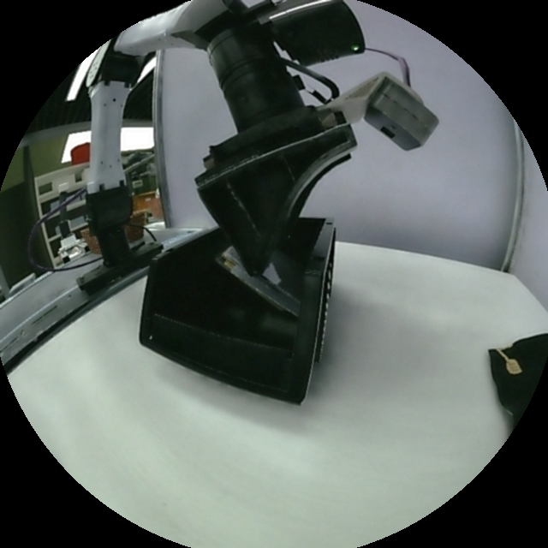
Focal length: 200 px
Q: Depth check: is the point at [261, 414] in front of the point at [463, 228] from the camera's point of view? Return a boolean.
A: true
Q: Depth check: is the point at [295, 298] in front of the point at [223, 353] from the camera's point of view? Return a boolean.
A: false
Q: Depth check: is the point at [305, 114] in front of the point at [189, 307] from the camera's point of view? Return a boolean.
A: true
Q: Could you work out the distance between the point at [163, 116] and the point at [189, 307]?
A: 74.3 centimetres
Q: What distance is the point at [163, 116] from the camera at?
A: 46.9 centimetres
Q: Give me the direct distance from the point at [261, 414] to the point at [295, 298].
A: 9.4 centimetres
